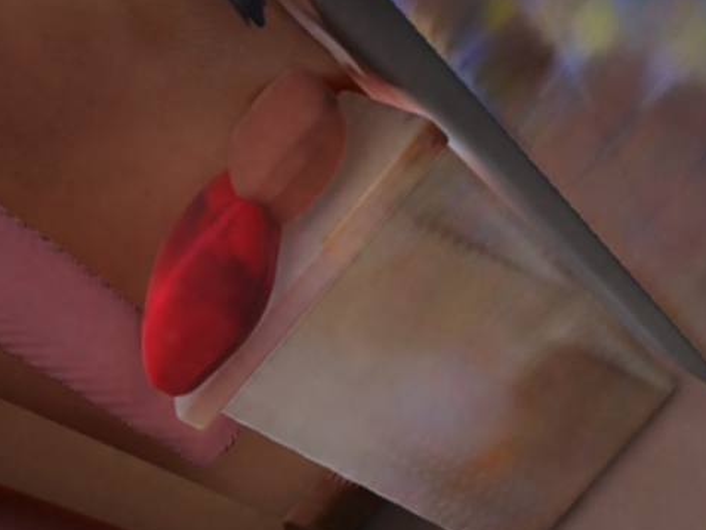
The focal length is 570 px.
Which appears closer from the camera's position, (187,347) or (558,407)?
(187,347)

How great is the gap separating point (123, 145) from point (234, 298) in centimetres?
27.4

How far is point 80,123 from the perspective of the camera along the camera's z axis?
53.8cm

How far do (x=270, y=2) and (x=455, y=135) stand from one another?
0.242 metres

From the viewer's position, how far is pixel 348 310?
1.510 feet

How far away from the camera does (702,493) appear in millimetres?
580

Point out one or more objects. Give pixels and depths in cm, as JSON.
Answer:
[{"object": "red pouch", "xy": [236, 270], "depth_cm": 38.5}, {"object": "reddish-brown rounded block", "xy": [276, 162], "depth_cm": 42.6}]

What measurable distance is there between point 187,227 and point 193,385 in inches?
4.94

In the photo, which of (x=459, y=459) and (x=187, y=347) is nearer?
(x=187, y=347)

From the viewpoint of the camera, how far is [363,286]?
456 millimetres

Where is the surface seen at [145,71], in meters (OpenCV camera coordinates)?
(-0.201, -0.187, 0.539)

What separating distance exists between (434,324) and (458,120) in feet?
0.578

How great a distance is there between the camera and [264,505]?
31.60 inches

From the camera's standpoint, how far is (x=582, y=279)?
0.619 m

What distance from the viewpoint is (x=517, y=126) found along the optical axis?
36.3cm

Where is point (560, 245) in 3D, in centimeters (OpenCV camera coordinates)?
(19.8, -2.0, 54.6)

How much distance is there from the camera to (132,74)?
0.536 m

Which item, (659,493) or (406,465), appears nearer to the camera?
(406,465)
